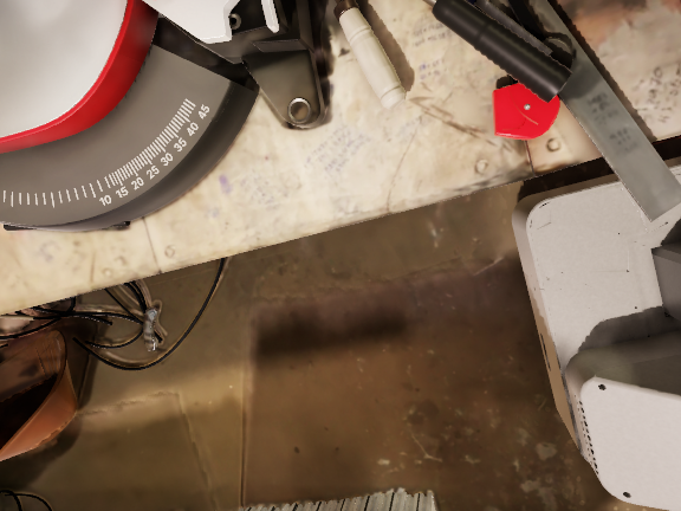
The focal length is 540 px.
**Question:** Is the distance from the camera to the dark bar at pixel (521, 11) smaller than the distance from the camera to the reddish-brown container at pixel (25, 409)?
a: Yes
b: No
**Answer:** a

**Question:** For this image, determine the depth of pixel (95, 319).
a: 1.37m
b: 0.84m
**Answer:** a

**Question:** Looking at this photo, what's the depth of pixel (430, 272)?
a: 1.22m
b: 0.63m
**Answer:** a

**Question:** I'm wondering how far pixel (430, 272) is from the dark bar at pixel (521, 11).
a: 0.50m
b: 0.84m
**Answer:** b

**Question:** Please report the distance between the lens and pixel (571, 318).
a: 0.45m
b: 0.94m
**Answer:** b

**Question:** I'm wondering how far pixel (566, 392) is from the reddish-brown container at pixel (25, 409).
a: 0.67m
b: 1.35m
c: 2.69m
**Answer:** b

